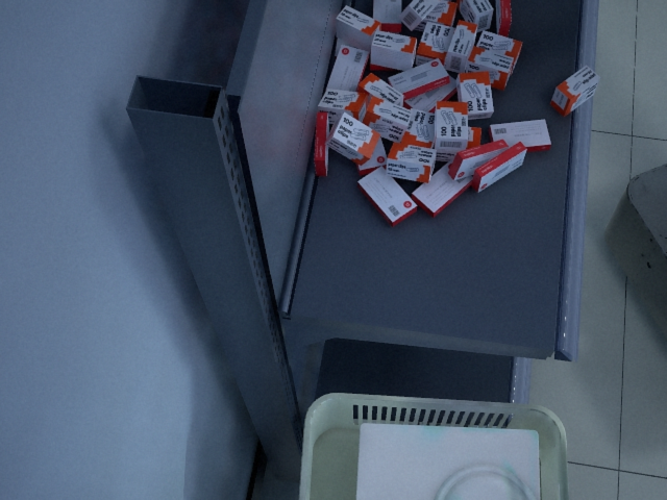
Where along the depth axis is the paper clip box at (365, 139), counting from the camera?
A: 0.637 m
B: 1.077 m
B

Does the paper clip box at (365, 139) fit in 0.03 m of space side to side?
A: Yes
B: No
B

